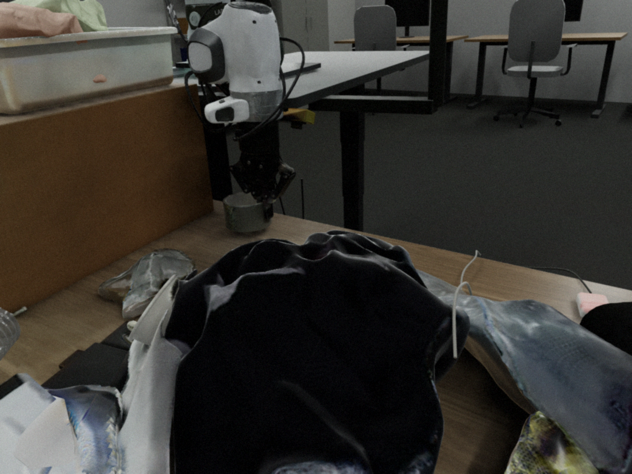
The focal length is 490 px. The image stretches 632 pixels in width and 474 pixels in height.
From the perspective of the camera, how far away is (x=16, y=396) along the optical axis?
1.542 ft

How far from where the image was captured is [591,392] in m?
0.417

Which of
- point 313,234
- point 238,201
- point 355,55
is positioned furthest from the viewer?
point 355,55

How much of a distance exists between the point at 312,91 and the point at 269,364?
79.0cm

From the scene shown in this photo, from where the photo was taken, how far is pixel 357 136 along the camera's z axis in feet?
6.804

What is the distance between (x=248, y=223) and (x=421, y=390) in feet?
1.831

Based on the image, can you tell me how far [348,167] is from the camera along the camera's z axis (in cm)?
215.4

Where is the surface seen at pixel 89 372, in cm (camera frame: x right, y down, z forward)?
(-25.4, 15.2, 55.1)

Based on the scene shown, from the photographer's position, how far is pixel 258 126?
2.521 feet

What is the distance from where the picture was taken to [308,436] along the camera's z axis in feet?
1.153

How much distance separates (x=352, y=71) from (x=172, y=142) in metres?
0.672

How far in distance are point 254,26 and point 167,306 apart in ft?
1.536

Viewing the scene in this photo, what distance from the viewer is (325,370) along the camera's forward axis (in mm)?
410

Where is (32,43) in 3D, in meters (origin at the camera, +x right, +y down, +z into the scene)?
(-0.381, -0.261, 0.660)

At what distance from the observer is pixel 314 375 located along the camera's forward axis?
407mm

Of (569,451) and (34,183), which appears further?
(34,183)

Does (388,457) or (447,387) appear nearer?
(388,457)

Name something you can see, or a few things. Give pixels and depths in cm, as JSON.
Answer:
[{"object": "white paper sheet", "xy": [57, 438], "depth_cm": 40.9}, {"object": "grey tape roll", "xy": [235, 214], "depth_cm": 88.5}, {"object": "white plastic bin", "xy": [52, 65], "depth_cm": 70.5}]
